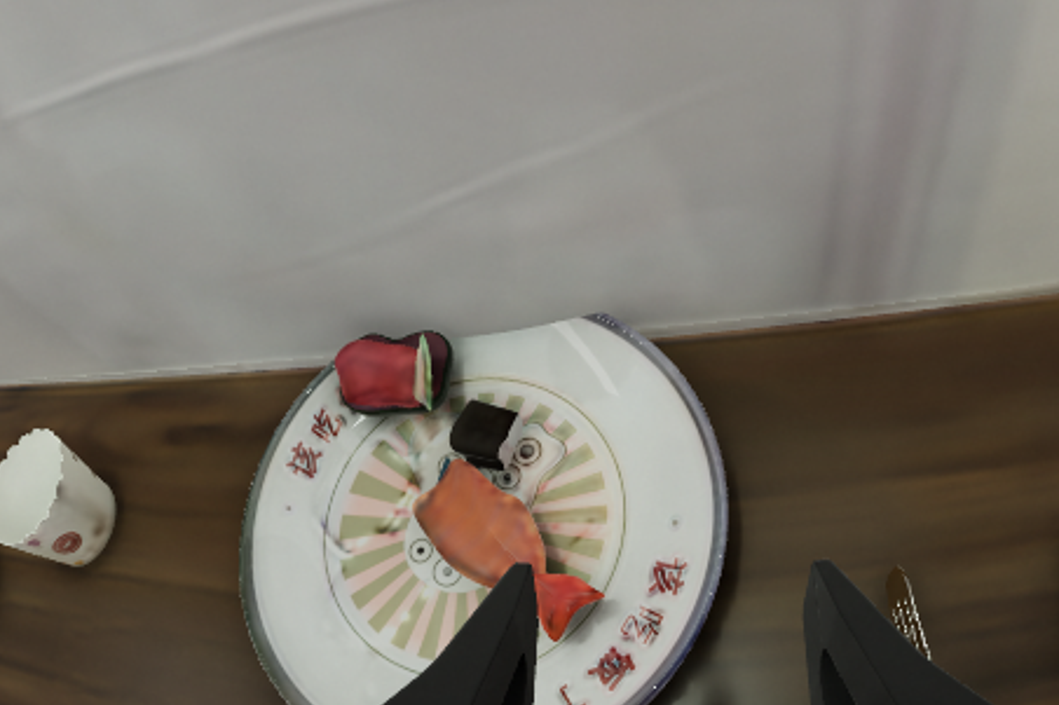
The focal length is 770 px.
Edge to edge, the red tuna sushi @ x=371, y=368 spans 30 millimetres.
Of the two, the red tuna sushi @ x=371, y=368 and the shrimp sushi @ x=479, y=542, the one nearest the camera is the shrimp sushi.
